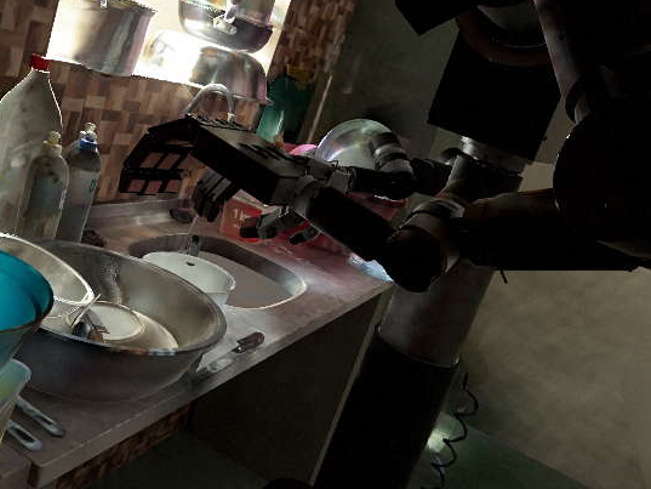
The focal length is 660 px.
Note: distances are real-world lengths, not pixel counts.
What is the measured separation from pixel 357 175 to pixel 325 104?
1.02m

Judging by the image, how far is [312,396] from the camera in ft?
7.13

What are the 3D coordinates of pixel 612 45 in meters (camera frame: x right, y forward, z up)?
(0.203, 0.473, 0.141)

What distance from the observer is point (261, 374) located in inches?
88.20

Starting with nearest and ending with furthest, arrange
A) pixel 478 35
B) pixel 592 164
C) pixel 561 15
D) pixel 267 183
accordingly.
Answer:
pixel 592 164, pixel 561 15, pixel 267 183, pixel 478 35

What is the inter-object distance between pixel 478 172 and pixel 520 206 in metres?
0.48

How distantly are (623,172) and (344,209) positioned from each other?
0.34m

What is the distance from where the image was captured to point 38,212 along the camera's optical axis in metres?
1.00

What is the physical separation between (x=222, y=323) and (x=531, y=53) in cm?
56.5

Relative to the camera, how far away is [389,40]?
211.2 cm

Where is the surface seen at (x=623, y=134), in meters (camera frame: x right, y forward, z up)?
(0.189, 0.423, 0.070)

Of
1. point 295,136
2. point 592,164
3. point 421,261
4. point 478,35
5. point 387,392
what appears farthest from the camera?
point 295,136

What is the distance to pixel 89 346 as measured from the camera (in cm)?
74.4

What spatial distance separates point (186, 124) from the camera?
0.79 metres

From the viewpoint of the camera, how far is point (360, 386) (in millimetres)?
1189

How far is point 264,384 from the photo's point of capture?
2.24 meters

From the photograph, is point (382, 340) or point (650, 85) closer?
point (650, 85)

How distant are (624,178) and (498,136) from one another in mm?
563

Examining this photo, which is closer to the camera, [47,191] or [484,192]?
[484,192]

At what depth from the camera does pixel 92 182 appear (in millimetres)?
1101

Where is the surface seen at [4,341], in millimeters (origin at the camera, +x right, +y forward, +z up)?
(-272, 553, -82)

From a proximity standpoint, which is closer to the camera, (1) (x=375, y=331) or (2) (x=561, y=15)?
(2) (x=561, y=15)

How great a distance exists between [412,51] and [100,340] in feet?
5.05
